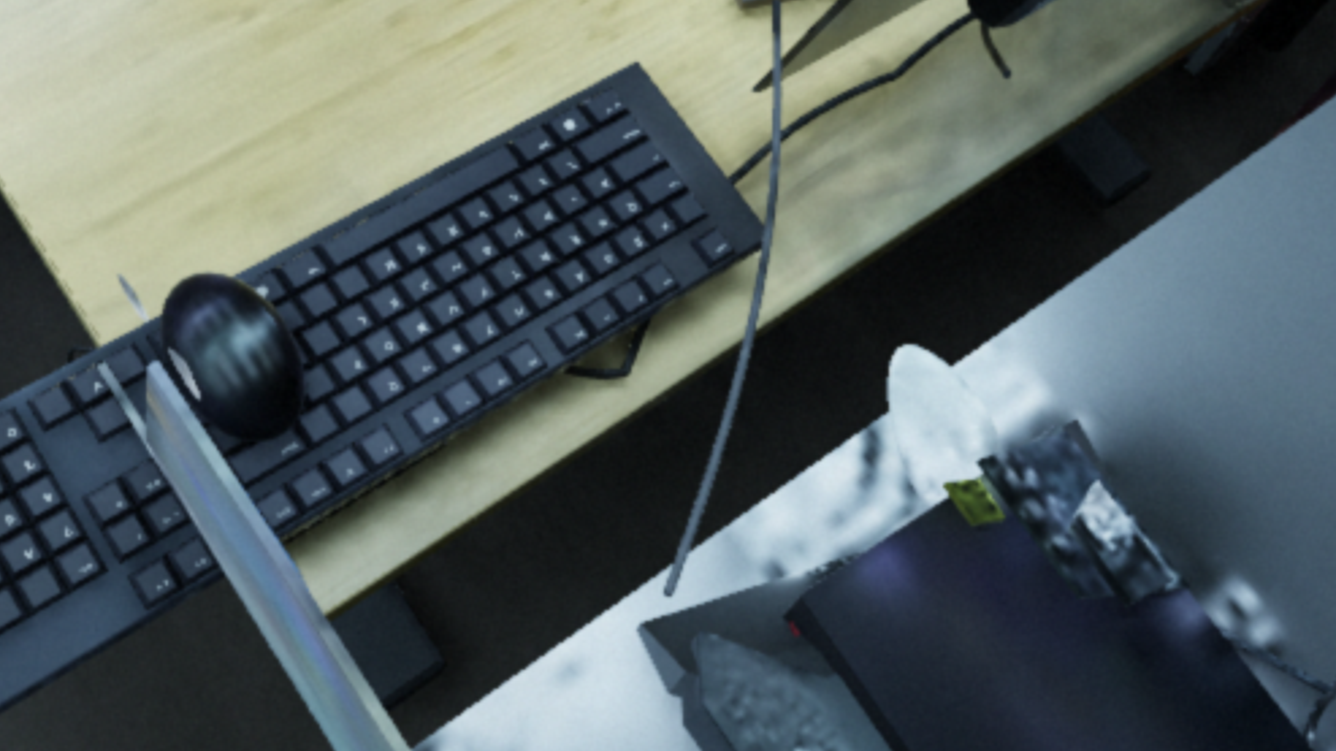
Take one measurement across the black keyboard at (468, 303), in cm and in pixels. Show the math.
True size ≈ 13.1 cm
Opposite edges: (398, 188), (523, 393)
Size in pixels = √((523 − 398)² + (393 − 188)²) = 240 px
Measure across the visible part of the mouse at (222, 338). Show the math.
True size ≈ 9.2 cm
Opposite edges: (191, 274), (273, 439)
Size in pixels = √((273 − 191)² + (439 − 274)²) = 184 px
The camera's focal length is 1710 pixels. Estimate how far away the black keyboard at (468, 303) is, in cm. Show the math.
Depth = focal length × true size / size in pixels = 1710 × 13.1 / 240 = 93.3 cm
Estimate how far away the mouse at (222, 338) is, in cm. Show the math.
Depth = focal length × true size / size in pixels = 1710 × 9.2 / 184 = 85.5 cm
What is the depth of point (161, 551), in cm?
80.5
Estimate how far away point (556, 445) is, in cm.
93.1
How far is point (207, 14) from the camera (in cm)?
102.1
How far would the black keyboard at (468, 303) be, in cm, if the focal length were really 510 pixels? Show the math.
Depth = focal length × true size / size in pixels = 510 × 13.1 / 240 = 27.8 cm
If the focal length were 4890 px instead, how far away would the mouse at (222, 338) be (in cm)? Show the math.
Depth = focal length × true size / size in pixels = 4890 × 9.2 / 184 = 244.5 cm
